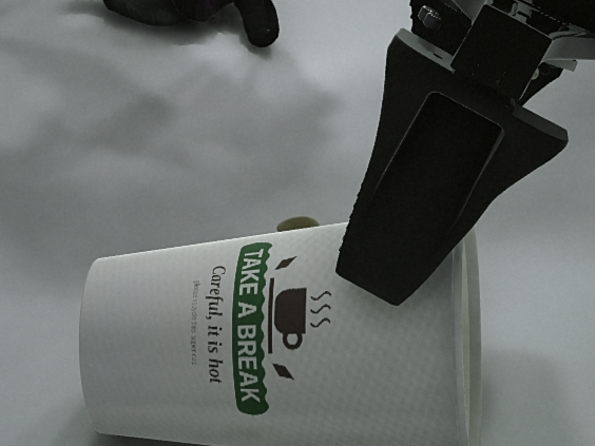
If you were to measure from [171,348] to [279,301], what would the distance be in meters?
0.04

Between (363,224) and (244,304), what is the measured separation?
0.177ft

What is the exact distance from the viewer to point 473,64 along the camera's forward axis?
519mm

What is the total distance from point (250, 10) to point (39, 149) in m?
0.13

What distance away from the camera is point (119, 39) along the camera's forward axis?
85.3 centimetres

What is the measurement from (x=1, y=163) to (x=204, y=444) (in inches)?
7.61

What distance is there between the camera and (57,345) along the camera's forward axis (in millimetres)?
677

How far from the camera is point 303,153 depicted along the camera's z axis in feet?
2.57

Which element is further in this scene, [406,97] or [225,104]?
[225,104]

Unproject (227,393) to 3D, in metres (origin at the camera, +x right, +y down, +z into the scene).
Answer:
(-0.021, 0.051, 0.596)

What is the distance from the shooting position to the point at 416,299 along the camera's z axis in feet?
1.90

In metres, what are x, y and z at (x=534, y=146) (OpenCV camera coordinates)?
(0.063, -0.020, 0.531)

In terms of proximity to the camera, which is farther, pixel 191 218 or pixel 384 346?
pixel 191 218

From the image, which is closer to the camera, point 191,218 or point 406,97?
point 406,97

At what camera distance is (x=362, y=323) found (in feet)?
1.91

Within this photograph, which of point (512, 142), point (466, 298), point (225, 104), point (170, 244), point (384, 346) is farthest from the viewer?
point (225, 104)

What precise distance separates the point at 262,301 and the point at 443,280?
0.06 metres

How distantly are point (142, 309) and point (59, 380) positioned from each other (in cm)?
7.2

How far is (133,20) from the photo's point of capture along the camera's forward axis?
0.87 meters

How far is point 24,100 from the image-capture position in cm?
80.9

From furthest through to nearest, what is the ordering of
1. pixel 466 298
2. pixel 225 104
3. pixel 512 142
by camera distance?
pixel 225 104, pixel 466 298, pixel 512 142

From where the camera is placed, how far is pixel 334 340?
0.58 meters

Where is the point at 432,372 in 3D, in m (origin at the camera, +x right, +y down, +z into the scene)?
(0.039, 0.043, 0.576)
